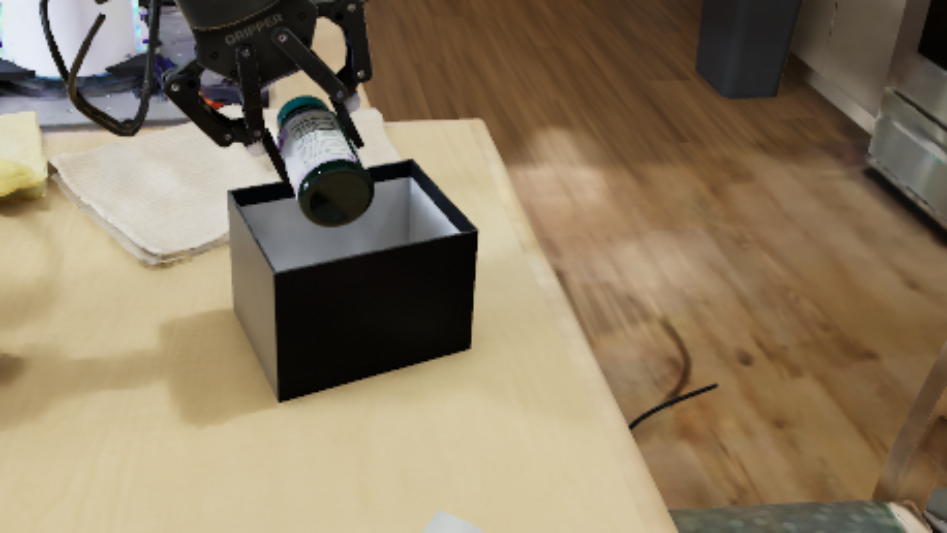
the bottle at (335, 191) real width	4.9 cm
